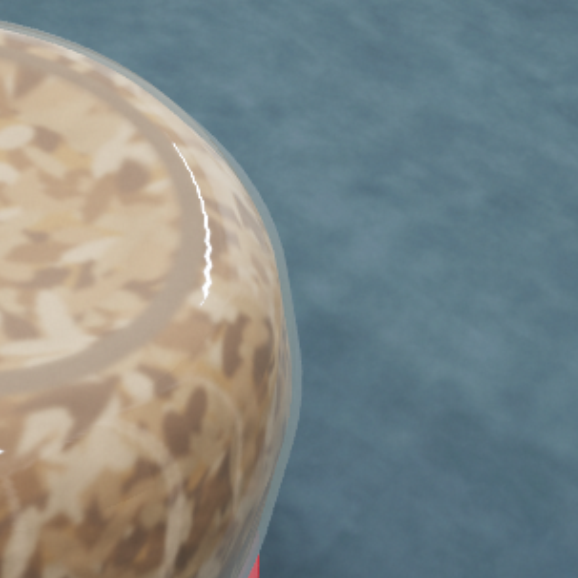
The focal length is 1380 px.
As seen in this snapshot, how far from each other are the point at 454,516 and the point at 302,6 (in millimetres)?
176

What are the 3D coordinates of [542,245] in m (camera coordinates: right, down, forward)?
(0.066, -0.011, 0.360)

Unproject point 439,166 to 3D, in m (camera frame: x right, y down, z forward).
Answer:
(0.040, -0.033, 0.372)

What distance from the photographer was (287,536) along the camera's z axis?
279 mm

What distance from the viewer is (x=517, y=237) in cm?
36.0

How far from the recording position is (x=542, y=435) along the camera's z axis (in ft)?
1.03

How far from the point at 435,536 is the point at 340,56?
0.16 metres

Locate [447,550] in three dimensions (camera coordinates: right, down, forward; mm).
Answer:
(33, 54, 287)

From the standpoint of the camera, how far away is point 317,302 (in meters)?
0.33

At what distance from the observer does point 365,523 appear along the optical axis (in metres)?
0.29

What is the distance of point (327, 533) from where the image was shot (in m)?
0.28

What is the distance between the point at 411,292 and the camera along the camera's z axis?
1.102 ft

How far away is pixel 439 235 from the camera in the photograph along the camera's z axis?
0.35m

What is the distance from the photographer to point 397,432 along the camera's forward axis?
1.001 feet
